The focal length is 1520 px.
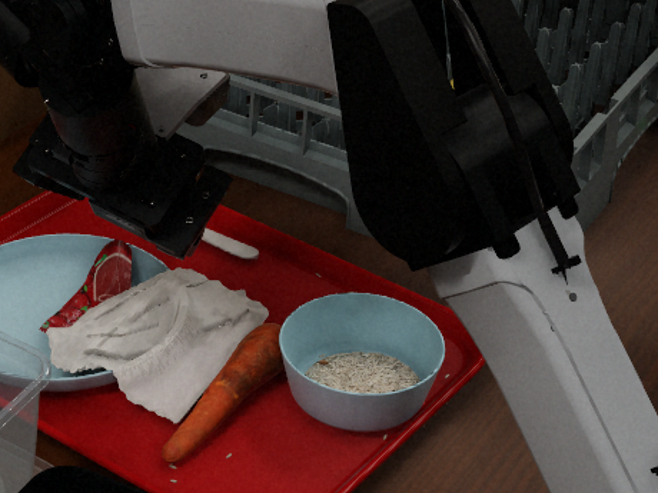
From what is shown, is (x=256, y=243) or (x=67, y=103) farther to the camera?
(x=256, y=243)

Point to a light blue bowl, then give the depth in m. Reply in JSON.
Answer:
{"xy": [395, 317], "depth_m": 1.133}

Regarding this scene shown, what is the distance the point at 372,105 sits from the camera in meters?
0.680

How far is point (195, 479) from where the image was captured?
1.026 meters

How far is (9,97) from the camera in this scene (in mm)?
1375

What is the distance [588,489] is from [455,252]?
129 millimetres

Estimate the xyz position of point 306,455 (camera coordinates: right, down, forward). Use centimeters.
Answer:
(-1.5, 14.5, 105.4)

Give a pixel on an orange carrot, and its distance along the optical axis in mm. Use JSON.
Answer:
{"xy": [256, 355], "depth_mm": 1093}

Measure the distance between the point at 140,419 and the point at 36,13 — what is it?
0.349 meters

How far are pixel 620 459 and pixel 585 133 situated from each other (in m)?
0.591

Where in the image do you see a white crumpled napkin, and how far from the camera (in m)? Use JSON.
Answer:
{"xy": [153, 369], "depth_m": 1.091}

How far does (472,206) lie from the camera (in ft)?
2.234

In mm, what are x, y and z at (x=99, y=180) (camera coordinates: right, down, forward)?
(-145, -42, 955)

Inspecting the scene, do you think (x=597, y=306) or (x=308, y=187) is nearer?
(x=597, y=306)

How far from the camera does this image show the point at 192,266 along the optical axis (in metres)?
1.233

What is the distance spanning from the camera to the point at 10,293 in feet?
3.873

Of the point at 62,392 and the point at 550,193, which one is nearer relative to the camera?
the point at 550,193

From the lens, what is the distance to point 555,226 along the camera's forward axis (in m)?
0.710

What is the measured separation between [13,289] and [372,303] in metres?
0.285

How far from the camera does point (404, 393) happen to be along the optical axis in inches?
41.16
